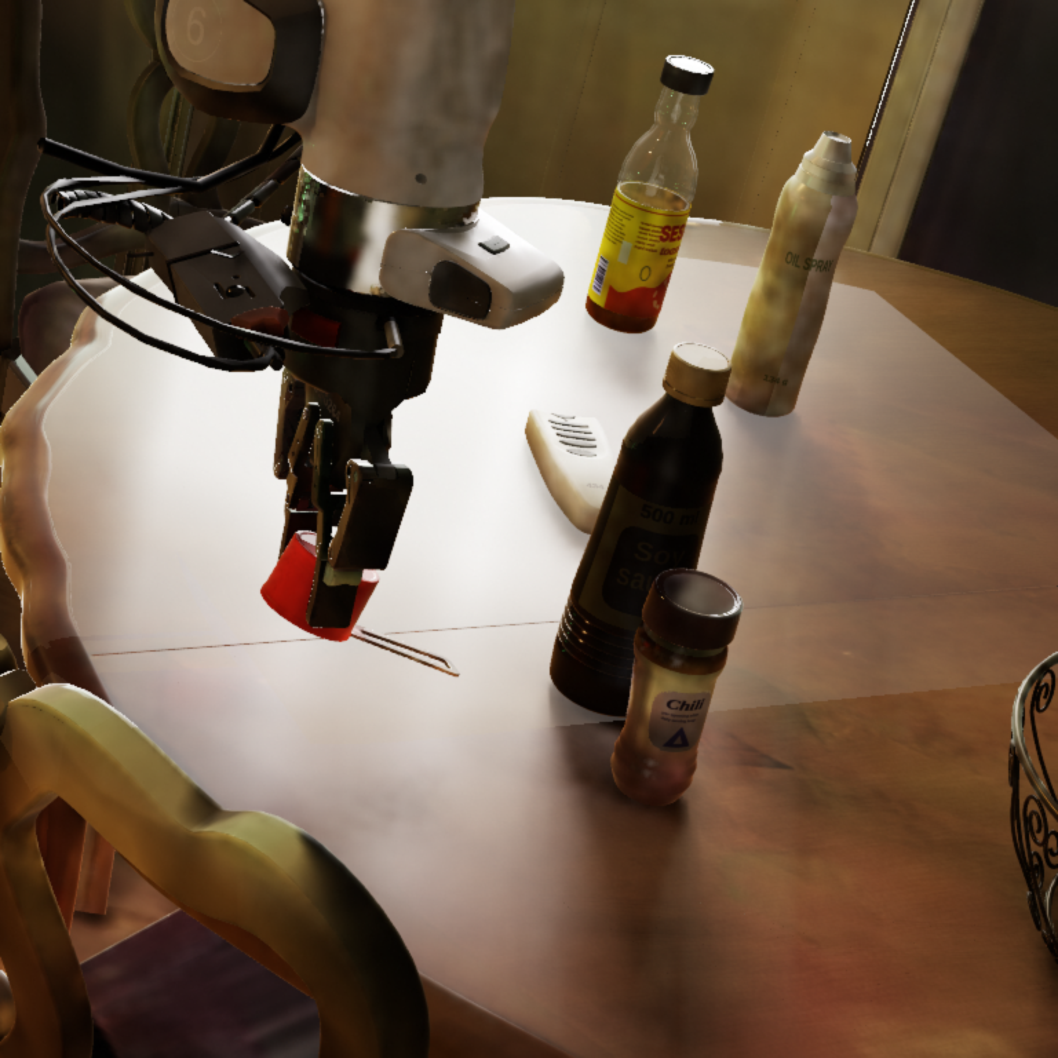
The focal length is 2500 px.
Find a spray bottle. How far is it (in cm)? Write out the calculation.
Pixel: (796, 232)
Edge pixels: (753, 412), (840, 133)
Apparent size = √((840 − 753)² + (412 − 133)²) = 292 px
Real size ≈ 20.8 cm
Distance from the camera = focal length × real size ÷ apparent size = 2500 × 20.8 ÷ 292 = 178.1 cm
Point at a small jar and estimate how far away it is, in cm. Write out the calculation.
Pixel: (660, 756)
Edge pixels: (627, 708), (702, 729)
Apparent size = √((702 − 627)² + (729 − 708)²) = 78 px
Real size ≈ 4.1 cm
Distance from the camera = focal length × real size ÷ apparent size = 2500 × 4.1 ÷ 78 = 131.4 cm
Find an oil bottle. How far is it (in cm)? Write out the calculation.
Pixel: (648, 178)
Edge pixels: (617, 331), (681, 92)
Apparent size = √((681 − 617)² + (331 − 92)²) = 247 px
Real size ≈ 18.3 cm
Distance from the camera = focal length × real size ÷ apparent size = 2500 × 18.3 ÷ 247 = 185.2 cm
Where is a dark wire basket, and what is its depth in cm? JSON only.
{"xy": [1028, 765], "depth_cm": 121.3}
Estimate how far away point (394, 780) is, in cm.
127.6
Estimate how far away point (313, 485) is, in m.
1.224
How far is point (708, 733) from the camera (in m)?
1.389
